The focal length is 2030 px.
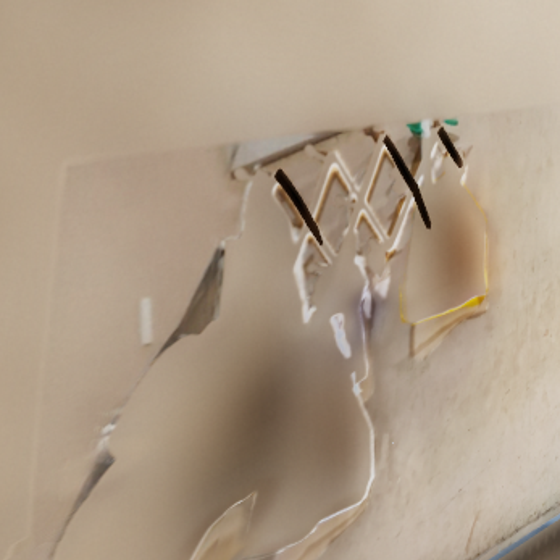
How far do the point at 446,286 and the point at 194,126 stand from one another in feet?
2.660

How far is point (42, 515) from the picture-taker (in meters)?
3.221

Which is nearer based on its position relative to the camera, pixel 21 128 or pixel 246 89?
pixel 21 128

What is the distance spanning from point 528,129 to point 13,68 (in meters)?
1.356

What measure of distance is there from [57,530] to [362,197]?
0.849 meters

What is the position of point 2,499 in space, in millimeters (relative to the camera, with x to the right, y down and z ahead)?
(-428, 339, 3147)

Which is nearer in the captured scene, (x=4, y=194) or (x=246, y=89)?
(x=4, y=194)

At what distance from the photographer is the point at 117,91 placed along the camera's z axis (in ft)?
10.349

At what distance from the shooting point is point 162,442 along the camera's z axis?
11.145ft

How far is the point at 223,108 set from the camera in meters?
3.346

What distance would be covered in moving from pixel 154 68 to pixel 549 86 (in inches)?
44.00

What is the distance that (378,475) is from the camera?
152.83 inches

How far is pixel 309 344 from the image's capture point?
3.634 m

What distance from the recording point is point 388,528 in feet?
12.949

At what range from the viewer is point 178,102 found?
128.45 inches

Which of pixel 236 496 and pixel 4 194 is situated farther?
pixel 236 496

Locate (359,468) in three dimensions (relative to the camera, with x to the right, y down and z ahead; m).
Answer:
(0.149, 0.356, 3.826)

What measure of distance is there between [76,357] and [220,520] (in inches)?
19.74

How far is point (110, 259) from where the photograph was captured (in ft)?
10.565

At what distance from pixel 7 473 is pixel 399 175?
1000 mm

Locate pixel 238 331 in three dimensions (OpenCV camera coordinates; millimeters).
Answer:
(-72, 88, 3487)
